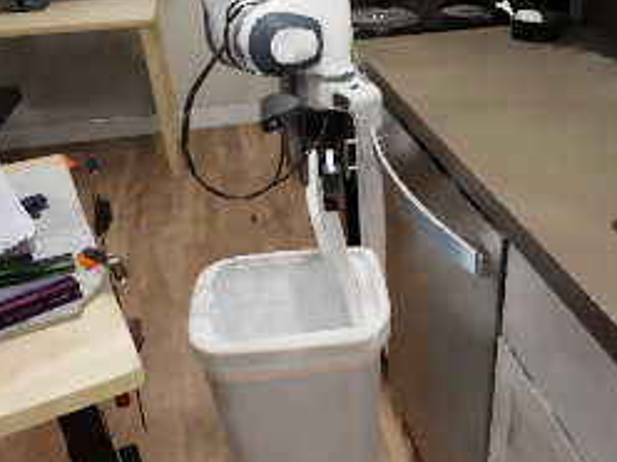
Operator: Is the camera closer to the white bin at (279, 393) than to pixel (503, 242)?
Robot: No.
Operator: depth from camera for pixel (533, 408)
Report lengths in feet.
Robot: About 2.7 feet.
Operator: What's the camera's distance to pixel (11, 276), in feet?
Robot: About 2.8 feet.
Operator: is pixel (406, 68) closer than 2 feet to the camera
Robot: No.
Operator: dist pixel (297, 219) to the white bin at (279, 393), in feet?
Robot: About 5.2 feet.
